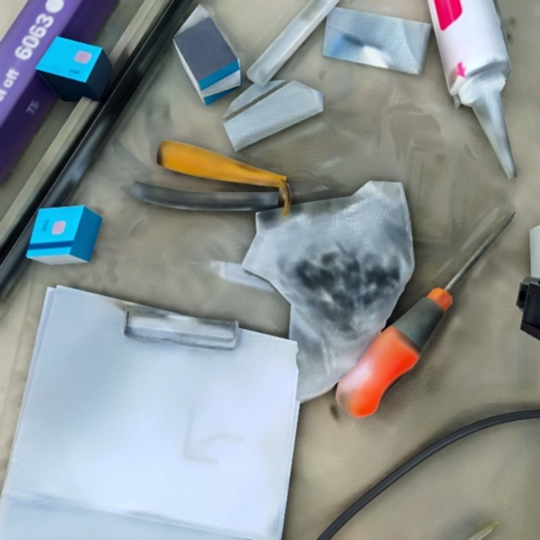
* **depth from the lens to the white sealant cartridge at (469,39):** 0.31 m.
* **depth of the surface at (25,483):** 0.29 m.
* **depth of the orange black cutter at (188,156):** 0.33 m.
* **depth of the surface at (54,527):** 0.29 m.
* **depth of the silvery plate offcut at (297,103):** 0.35 m.
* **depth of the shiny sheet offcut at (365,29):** 0.36 m.
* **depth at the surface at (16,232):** 0.34 m.
